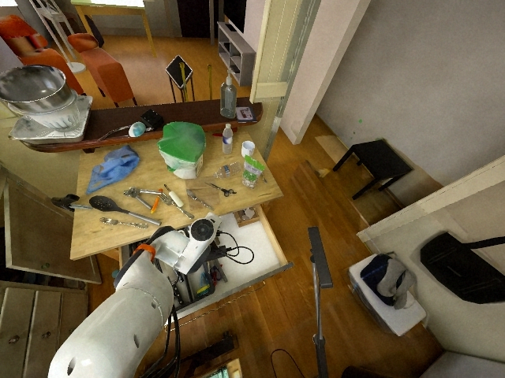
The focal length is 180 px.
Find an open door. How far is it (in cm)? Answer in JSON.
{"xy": [35, 227], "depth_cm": 105.3}
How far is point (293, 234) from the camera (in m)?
1.928
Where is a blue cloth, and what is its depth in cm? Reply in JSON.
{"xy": [107, 176], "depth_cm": 97.1}
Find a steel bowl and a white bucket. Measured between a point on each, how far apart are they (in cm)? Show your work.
Steel bowl: pixel (23, 84), depth: about 80.1 cm
White bucket: pixel (177, 151), depth: about 86.0 cm
Offset in the image plane: about 72.9 cm
Depth offset = 86.0 - 80.1 = 5.9 cm
Total distance = sqrt(offset in the image plane^2 + depth offset^2) = sqrt(72.9^2 + 5.9^2) = 73.1 cm
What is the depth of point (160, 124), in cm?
102.0
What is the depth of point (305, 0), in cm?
92.2
